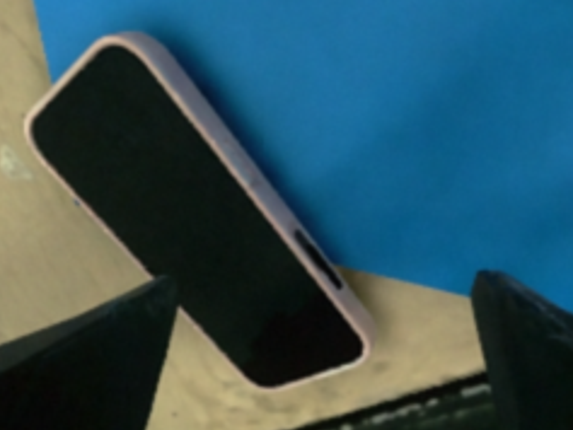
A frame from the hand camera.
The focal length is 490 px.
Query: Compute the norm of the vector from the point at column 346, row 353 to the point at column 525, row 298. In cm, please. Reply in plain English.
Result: The distance is about 11 cm.
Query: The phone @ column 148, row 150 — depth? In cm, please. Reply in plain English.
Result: It's about 20 cm away.
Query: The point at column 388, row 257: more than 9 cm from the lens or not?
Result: yes
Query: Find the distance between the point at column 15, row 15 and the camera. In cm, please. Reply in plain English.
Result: I'd say 22 cm.
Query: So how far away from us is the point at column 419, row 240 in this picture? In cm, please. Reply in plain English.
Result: It's 18 cm away.
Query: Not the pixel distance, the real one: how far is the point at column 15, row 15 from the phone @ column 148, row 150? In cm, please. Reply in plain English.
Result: I get 8 cm.
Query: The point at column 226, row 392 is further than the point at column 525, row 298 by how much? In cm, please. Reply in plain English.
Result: The point at column 226, row 392 is 16 cm farther back.
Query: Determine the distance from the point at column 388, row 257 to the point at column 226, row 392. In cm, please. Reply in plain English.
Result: That's roughly 13 cm.
